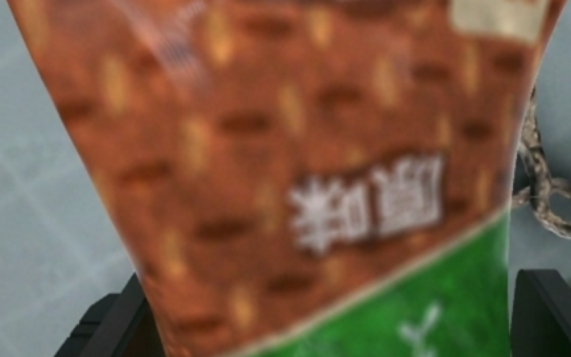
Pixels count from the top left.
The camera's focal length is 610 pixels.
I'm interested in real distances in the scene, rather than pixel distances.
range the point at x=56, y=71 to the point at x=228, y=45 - 1.0 in
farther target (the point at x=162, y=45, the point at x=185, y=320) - The point at x=185, y=320
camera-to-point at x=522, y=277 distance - 4.8 in
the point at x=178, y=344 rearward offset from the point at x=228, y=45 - 1.0 in
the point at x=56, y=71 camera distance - 3.5 in
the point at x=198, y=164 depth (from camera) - 3.4 in
